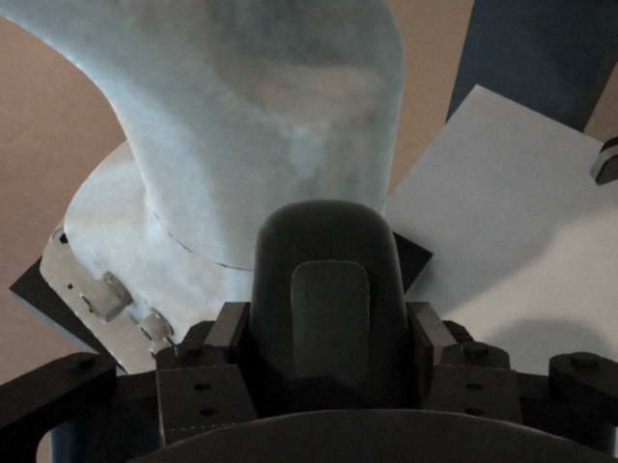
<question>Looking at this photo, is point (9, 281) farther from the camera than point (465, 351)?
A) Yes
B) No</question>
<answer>A</answer>
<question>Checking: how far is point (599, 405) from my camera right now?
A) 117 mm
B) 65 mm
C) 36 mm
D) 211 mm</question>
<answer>A</answer>
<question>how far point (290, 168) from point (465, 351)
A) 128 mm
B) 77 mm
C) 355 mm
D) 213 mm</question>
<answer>A</answer>
